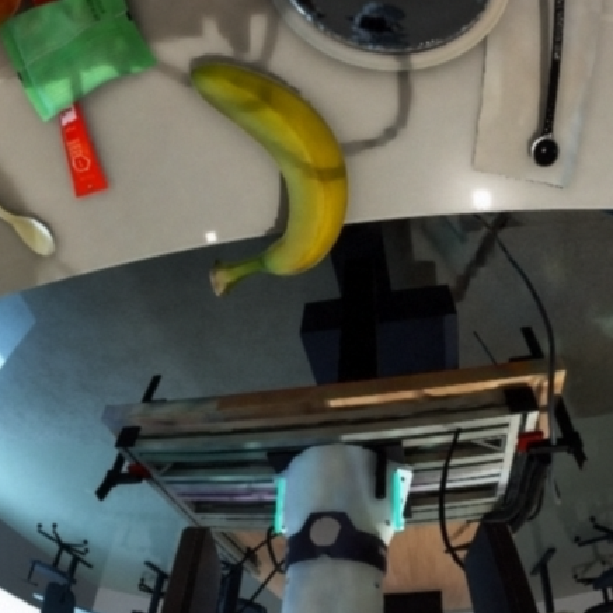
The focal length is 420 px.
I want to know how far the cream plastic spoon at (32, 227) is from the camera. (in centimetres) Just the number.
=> 33.8
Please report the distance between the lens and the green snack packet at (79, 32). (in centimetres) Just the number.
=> 21.4
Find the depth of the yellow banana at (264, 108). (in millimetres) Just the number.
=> 238
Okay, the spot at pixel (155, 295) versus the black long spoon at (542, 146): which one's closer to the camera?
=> black long spoon at (542, 146)
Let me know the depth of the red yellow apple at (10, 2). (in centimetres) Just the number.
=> 19.0
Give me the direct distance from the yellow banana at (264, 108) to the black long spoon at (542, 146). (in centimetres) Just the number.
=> 19.4
